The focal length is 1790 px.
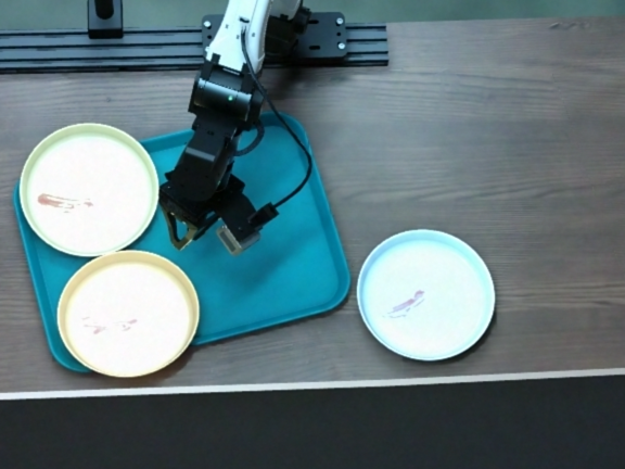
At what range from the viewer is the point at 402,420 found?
147.7cm

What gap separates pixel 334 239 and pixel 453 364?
23.1 cm

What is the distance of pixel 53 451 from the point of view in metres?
1.51

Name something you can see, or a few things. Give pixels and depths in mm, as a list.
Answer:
- pale yellow plate (86, 190): 2415 mm
- white plate (447, 282): 2411 mm

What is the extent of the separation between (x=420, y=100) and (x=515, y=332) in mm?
362

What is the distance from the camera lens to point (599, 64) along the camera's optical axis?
2.55m

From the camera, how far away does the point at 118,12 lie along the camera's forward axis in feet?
8.14

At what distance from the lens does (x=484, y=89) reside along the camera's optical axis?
2.53m

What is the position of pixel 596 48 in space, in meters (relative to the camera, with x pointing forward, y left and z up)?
(2.563, -0.407, 0.267)

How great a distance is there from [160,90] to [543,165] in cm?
54.3

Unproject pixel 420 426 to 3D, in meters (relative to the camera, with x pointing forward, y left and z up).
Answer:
(1.497, -0.090, -0.160)

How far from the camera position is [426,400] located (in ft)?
4.67

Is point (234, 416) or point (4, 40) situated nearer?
point (234, 416)

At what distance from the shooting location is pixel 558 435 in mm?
1560

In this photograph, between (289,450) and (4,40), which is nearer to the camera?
(289,450)

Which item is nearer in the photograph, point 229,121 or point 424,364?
point 229,121

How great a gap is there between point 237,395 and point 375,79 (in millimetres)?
1201

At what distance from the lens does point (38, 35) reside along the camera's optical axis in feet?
8.21
